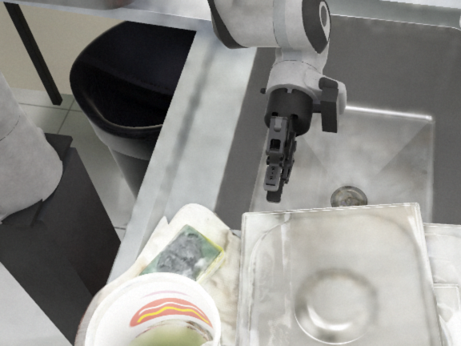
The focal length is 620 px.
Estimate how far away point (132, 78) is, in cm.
179.4
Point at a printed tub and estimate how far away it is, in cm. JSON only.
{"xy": [134, 298], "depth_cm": 76.6}
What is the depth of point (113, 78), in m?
1.726
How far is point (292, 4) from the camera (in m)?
0.928
